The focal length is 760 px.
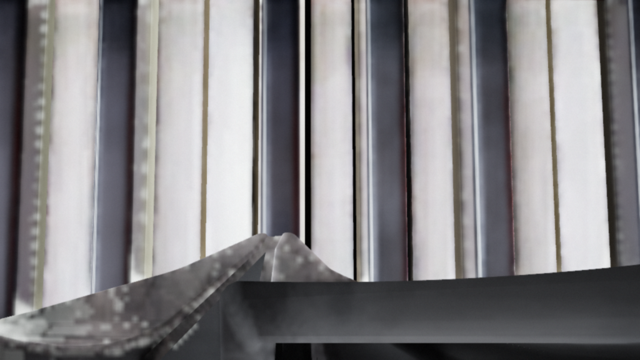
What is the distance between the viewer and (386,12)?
0.195 meters

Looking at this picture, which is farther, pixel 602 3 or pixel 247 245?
pixel 602 3

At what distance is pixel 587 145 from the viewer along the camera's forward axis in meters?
0.206

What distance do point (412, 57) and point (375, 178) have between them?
0.039 metres

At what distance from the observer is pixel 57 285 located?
199 mm

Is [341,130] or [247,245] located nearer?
[247,245]

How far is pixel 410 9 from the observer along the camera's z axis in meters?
0.210

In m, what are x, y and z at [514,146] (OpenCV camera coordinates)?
(0.052, -0.009, 0.205)

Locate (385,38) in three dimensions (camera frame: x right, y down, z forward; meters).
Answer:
(0.017, -0.036, 0.195)

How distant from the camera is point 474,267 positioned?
7.52 inches

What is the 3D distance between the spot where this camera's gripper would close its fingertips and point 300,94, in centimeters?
9.3

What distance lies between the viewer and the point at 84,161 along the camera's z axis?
0.203 m

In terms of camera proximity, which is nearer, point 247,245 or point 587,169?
point 247,245

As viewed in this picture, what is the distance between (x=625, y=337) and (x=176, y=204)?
18.2 centimetres

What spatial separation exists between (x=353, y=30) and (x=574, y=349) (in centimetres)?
21.7

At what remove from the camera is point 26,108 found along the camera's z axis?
0.640 feet

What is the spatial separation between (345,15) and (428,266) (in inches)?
2.82

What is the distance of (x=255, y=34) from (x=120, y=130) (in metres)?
0.050

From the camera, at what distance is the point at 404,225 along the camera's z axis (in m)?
0.190

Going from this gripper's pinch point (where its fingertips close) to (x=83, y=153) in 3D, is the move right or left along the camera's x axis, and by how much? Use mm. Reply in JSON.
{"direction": "left", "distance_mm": 56}

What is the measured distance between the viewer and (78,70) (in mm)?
206

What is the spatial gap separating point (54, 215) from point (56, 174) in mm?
11

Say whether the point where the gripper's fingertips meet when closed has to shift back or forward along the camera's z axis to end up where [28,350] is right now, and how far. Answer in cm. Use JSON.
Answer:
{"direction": "back", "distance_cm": 8.5}

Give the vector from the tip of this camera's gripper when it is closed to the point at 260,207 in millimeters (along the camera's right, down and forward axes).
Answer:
(-8, -5, 81)

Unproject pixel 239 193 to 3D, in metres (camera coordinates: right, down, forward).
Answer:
(-0.021, 0.004, 0.203)
